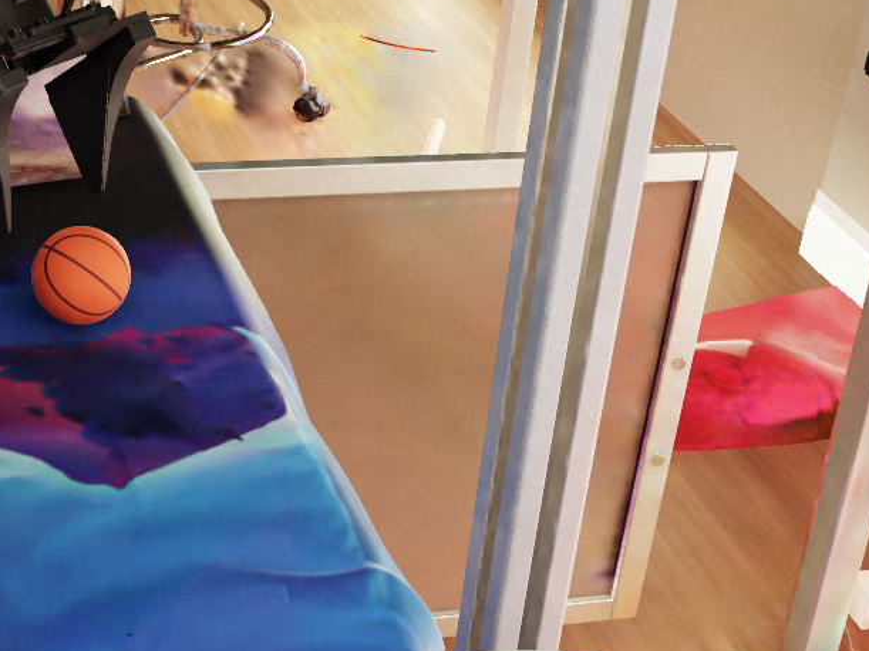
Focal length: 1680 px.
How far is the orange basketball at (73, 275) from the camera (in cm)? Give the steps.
True size ≈ 6.0 cm
Endpoints: (31, 275), (130, 275)
Size in the image = 130 - 31 = 99 px
Depth = focal length * true size / size in the image = 1680 * 6.0 / 99 = 101.8 cm
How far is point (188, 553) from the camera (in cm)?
87.5
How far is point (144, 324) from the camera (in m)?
1.059
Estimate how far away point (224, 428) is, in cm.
97.2
